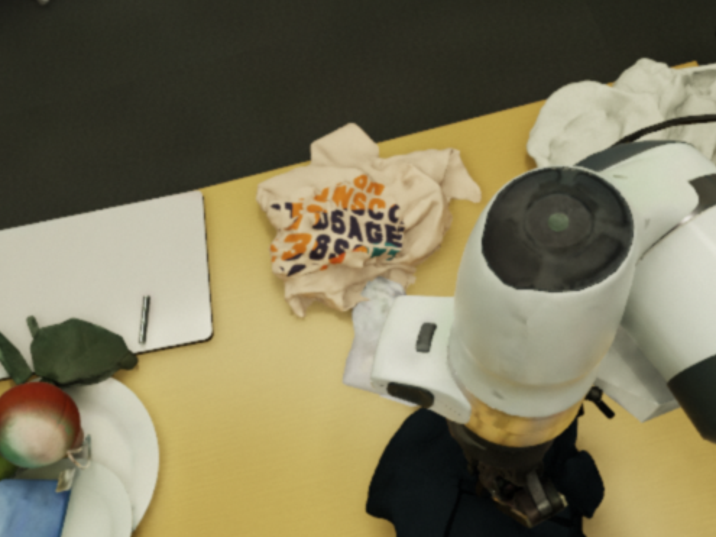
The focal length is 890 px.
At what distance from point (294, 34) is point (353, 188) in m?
1.306

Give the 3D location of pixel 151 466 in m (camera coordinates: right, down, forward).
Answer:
(-0.208, 0.199, 0.892)

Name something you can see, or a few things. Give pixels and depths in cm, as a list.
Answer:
- peach shirt [324, 226]: 92.1 cm
- white board [117, 267]: 102.2 cm

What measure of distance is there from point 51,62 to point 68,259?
4.513 feet

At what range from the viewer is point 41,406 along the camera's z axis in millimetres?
836

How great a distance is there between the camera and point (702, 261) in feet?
1.486

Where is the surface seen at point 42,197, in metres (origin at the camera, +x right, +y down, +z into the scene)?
(-0.728, -0.164, 2.030)

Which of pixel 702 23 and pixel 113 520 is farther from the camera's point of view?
pixel 702 23

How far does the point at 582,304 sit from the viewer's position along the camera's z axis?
1.371 feet

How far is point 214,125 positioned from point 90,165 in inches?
12.04

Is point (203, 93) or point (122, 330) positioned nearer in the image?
point (122, 330)

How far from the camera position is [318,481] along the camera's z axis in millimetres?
881

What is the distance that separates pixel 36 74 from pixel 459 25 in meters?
1.063

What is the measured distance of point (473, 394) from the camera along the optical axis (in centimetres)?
51.7

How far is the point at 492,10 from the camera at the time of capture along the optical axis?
2.116 m

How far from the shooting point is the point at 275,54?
214.4 cm

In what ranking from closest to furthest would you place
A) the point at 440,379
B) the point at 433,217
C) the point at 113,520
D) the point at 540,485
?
the point at 440,379
the point at 540,485
the point at 113,520
the point at 433,217

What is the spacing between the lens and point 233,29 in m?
2.202
